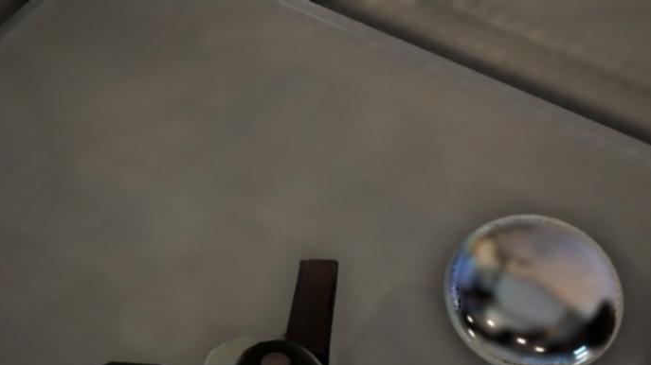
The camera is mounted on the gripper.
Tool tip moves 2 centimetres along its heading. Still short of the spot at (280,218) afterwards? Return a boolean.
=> true
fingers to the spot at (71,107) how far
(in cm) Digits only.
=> 11.8
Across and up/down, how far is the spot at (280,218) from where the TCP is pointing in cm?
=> 4.4 to the left, then 0.4 up
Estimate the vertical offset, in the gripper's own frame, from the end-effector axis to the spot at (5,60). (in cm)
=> 3.2 up
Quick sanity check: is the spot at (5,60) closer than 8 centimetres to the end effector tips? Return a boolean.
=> false
